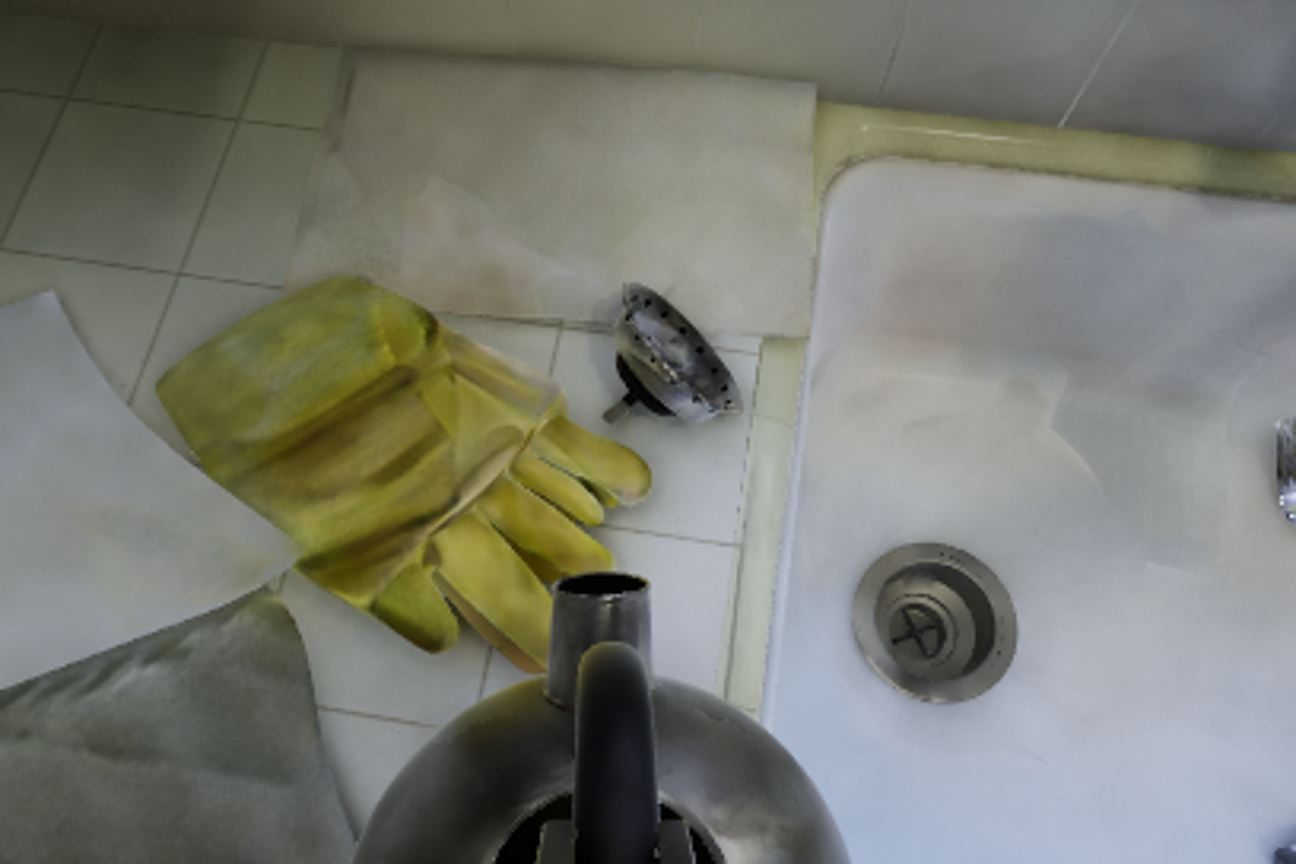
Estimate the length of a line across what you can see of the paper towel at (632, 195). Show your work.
Actual size: about 29.2 cm
Endpoints: (311, 169), (812, 210)
Size in the image = sqrt((812 - 311)^2 + (210 - 169)^2) = 503 px
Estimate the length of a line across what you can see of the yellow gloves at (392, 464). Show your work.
Actual size: about 13.9 cm
Endpoints: (319, 587), (469, 336)
Size in the image = sqrt((469 - 319)^2 + (587 - 336)^2) = 292 px
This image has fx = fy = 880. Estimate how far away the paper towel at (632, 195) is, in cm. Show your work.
Depth = focal length * actual size / size in the image = 880 * 29.2 / 503 = 51.1 cm
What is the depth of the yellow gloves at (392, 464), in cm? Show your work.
Depth = focal length * actual size / size in the image = 880 * 13.9 / 292 = 41.9 cm
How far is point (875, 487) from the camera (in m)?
0.64
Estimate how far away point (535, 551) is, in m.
0.41
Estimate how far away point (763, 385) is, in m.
0.47
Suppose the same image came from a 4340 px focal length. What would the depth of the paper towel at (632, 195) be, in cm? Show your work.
Depth = focal length * actual size / size in the image = 4340 * 29.2 / 503 = 251.9 cm
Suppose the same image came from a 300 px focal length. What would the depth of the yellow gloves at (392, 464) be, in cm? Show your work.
Depth = focal length * actual size / size in the image = 300 * 13.9 / 292 = 14.3 cm
